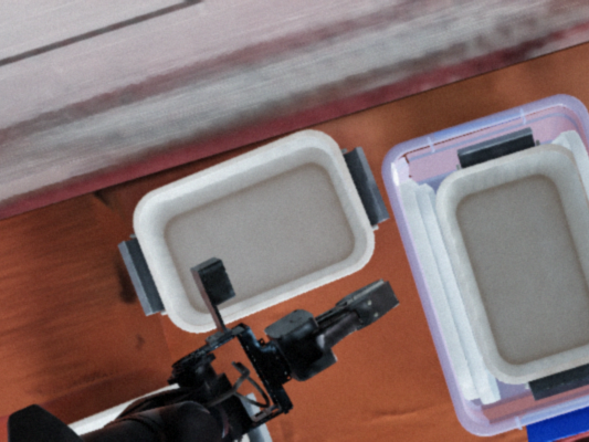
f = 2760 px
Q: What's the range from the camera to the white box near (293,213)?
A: 3.11 m
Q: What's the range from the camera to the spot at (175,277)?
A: 3.08 m
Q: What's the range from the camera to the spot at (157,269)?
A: 2.98 m
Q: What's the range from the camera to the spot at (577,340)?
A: 3.08 m
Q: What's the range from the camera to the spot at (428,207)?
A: 2.93 m
